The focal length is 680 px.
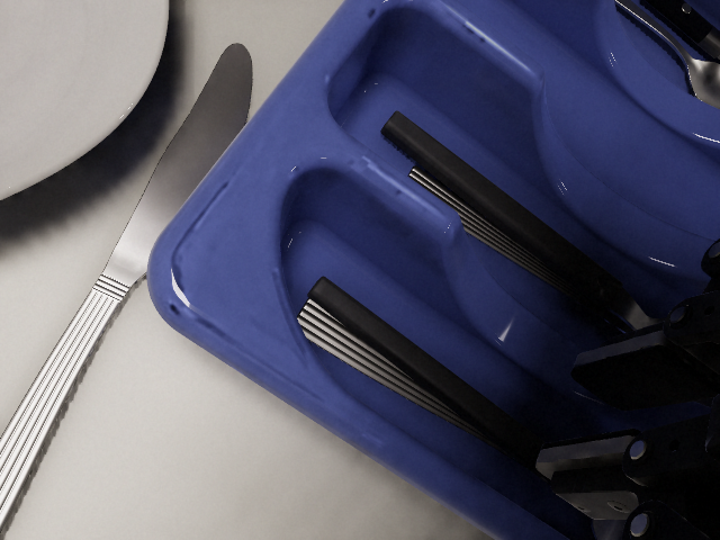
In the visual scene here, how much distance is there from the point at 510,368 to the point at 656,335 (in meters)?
0.09

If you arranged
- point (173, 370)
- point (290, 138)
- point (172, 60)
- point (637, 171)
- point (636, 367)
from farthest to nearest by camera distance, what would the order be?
1. point (637, 171)
2. point (172, 60)
3. point (173, 370)
4. point (290, 138)
5. point (636, 367)

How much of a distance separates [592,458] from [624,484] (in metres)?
0.01

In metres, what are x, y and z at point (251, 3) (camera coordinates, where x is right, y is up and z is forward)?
(-0.042, 0.103, 0.263)

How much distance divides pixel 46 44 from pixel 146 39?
0.04 metres

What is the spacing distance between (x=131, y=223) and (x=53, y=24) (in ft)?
0.23

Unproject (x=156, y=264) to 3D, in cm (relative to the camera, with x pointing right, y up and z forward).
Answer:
(-5.5, 0.1, 18.4)

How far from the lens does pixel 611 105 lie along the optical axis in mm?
301

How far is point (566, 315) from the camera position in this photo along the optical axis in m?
0.27

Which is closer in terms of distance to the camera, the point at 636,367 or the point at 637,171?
the point at 636,367

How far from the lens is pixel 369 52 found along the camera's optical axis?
0.802 feet

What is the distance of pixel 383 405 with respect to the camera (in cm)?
24.0

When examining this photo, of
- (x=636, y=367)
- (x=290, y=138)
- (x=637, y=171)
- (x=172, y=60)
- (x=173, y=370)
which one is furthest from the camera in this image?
(x=637, y=171)

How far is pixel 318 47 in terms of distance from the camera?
0.21m

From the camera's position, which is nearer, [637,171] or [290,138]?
[290,138]

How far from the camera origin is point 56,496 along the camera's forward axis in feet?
0.68

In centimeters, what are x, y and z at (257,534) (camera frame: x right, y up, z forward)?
(-3.3, -8.6, 22.0)

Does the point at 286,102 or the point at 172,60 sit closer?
the point at 286,102

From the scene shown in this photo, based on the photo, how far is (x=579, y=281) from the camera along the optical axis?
0.853ft

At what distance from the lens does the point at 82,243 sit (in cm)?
22.5

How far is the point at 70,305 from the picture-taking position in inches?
8.64

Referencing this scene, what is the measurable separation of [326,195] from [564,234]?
0.11m

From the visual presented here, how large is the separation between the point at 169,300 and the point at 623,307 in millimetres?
175
